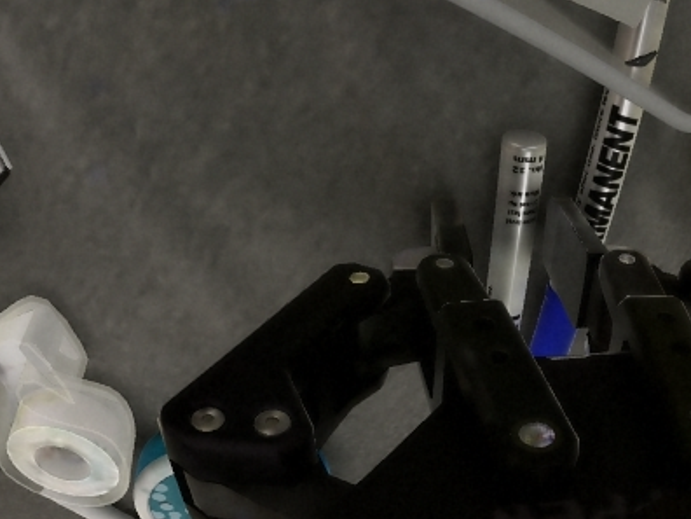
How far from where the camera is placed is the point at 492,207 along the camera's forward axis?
0.170 meters

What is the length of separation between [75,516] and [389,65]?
0.795 ft

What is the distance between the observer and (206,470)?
81 mm

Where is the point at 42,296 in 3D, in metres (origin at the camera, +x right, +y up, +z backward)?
(-0.096, -0.014, -0.167)

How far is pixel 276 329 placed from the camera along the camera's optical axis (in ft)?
0.338

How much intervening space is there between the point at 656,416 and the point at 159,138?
129 millimetres

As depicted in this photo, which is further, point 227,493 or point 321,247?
point 321,247

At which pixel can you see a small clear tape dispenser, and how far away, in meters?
(37,432), 0.173 meters

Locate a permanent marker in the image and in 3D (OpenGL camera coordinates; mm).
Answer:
[512,172], at (45, 23, -151)

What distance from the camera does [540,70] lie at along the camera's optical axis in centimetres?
14.5

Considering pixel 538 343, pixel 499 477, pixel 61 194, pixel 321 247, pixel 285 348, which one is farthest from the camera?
pixel 538 343

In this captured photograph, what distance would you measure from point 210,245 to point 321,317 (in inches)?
2.69

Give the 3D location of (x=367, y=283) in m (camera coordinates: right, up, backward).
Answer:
(0.004, -0.005, -0.117)

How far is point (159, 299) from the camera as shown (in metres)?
0.173

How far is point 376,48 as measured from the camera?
0.448ft

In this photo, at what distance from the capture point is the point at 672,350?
0.271 feet

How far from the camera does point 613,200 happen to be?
0.157 m

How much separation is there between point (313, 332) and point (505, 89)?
0.292 feet

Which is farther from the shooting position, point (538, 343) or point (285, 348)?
point (538, 343)
